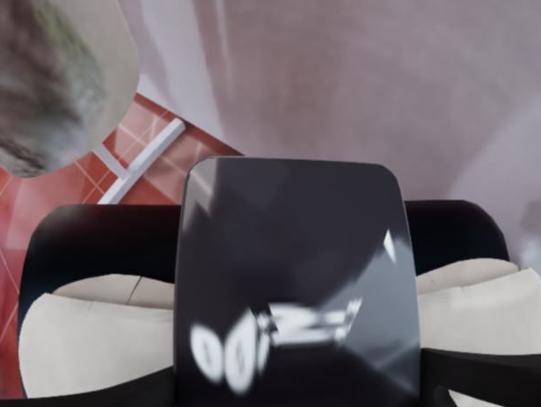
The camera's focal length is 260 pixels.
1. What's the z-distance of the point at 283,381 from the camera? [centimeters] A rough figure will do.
about 6 cm
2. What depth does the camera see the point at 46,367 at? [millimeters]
about 83 mm
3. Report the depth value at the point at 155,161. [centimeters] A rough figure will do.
about 60 cm
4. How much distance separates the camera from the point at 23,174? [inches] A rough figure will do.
about 5 in
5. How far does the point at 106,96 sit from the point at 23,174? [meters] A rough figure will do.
about 0.10 m
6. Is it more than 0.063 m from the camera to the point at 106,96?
yes
